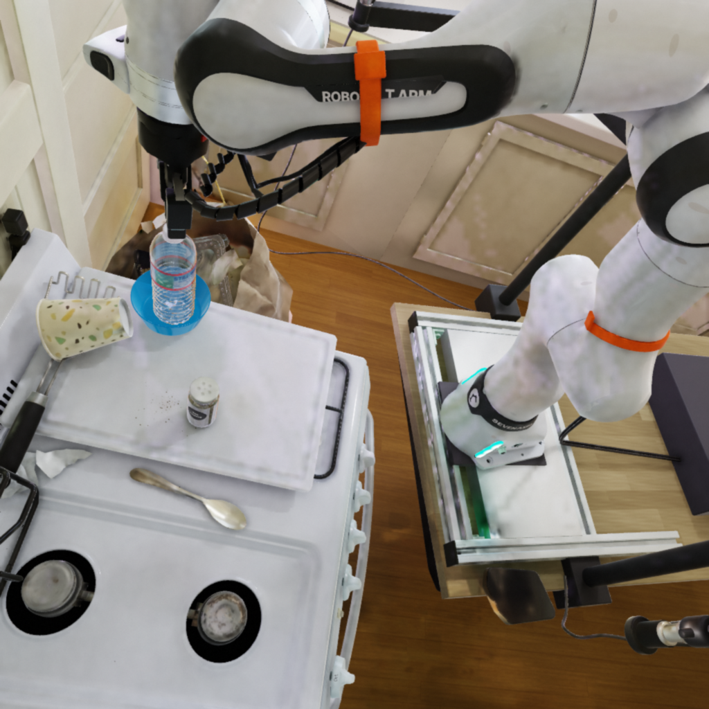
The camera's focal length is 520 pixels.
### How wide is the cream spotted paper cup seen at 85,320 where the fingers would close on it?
Approximately 76 mm

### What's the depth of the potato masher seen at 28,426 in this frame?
Approximately 694 mm

